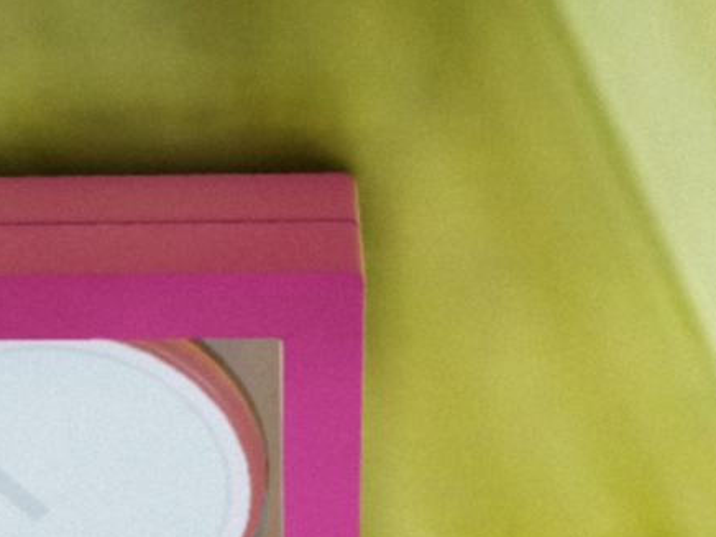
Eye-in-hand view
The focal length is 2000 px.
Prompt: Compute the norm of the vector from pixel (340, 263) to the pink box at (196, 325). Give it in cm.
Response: About 1.6 centimetres.

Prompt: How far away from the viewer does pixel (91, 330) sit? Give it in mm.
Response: About 201 millimetres.

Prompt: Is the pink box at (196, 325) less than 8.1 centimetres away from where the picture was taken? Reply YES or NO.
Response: NO.

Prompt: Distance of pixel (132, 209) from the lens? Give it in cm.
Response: About 20.7 centimetres.

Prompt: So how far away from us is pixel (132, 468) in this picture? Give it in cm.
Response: About 22.0 centimetres.

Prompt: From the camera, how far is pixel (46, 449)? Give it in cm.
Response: About 21.8 centimetres.

